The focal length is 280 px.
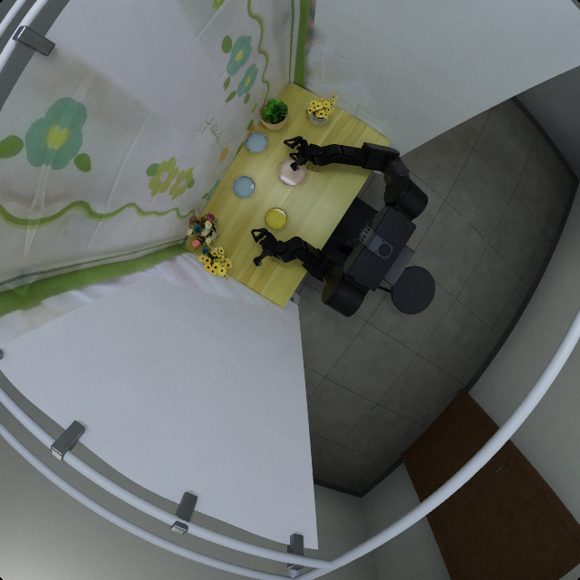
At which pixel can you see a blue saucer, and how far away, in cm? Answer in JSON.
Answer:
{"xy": [260, 144], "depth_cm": 122.6}

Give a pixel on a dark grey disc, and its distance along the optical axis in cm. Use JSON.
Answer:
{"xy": [413, 293], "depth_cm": 168.2}

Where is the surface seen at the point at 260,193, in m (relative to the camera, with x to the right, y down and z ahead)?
(-0.141, -0.461, 1.285)

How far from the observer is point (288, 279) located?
1.38 meters

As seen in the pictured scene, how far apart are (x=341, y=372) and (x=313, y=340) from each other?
40.2cm

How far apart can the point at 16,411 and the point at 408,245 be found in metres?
2.31

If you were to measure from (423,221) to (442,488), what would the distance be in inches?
84.15

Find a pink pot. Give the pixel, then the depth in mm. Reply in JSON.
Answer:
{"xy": [277, 110], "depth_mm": 1081}

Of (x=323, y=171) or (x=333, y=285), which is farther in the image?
(x=323, y=171)

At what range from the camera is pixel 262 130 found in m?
1.21

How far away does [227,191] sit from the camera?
128.2cm

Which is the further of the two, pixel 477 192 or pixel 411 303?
pixel 477 192

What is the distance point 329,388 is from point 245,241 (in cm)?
160.0

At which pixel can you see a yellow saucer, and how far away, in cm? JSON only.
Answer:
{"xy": [273, 218], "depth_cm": 131.1}

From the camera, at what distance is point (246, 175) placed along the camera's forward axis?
4.149 feet

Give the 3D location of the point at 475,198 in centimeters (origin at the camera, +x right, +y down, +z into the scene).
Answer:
(158.9, -78.1, 196.2)

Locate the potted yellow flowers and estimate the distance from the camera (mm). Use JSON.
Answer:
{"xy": [212, 257], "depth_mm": 1248}

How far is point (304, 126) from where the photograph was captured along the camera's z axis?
47.49 inches

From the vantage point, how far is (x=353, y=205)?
69.80 inches

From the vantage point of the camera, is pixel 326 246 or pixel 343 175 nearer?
pixel 343 175

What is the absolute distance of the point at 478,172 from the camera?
190.7 cm

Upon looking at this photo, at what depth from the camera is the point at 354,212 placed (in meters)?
1.78
